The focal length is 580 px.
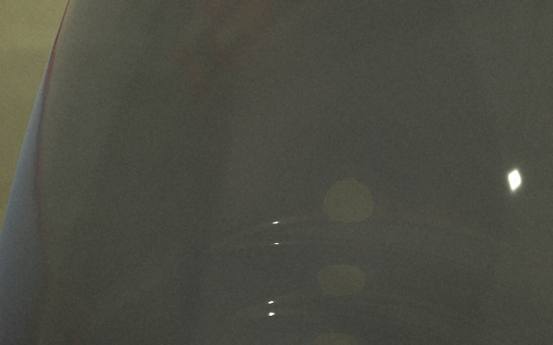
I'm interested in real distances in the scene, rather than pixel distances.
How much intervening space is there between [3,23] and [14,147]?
0.021 meters

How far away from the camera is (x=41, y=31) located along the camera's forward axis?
0.300 ft

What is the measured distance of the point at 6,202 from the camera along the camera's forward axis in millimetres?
105

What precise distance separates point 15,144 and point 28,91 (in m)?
0.010

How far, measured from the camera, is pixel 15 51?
9.3 cm

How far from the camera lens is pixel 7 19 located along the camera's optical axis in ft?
0.298

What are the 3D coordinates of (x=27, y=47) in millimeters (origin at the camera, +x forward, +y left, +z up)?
(93, 40, 20)

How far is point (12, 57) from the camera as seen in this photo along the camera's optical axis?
93 mm

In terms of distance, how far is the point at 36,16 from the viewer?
0.091 meters

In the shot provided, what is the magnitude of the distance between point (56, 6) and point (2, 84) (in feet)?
0.056

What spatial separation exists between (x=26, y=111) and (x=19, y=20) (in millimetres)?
15

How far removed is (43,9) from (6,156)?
2.7cm

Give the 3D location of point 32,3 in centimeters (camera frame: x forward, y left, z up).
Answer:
(9.0, 3.8, 2.6)

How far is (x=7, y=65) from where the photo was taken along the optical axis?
0.094 meters

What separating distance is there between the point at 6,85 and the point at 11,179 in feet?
0.057

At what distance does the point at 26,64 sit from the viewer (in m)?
0.094

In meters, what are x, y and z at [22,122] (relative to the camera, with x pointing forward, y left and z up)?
(0.098, 0.043, 0.008)

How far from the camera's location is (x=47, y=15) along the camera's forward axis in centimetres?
9.0
